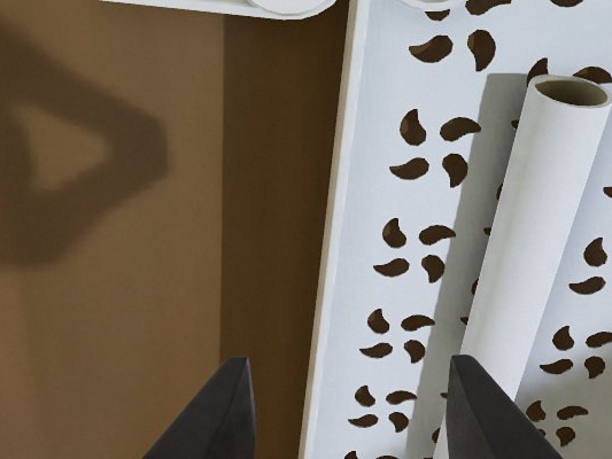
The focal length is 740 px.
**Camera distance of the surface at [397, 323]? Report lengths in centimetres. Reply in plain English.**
The surface at [397, 323] has a depth from the camera of 20.0 centimetres.

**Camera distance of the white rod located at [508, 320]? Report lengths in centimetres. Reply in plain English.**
The white rod located at [508, 320] has a depth from the camera of 17.7 centimetres.

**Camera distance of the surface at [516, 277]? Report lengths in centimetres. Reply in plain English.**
The surface at [516, 277] has a depth from the camera of 16.9 centimetres.

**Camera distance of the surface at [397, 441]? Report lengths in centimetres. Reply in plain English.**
The surface at [397, 441] has a depth from the camera of 22.7 centimetres.

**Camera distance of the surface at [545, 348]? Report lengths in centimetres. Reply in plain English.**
The surface at [545, 348] has a depth from the camera of 20.3 centimetres.

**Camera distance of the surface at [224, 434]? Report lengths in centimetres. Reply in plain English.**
The surface at [224, 434] has a depth from the camera of 8.7 centimetres.

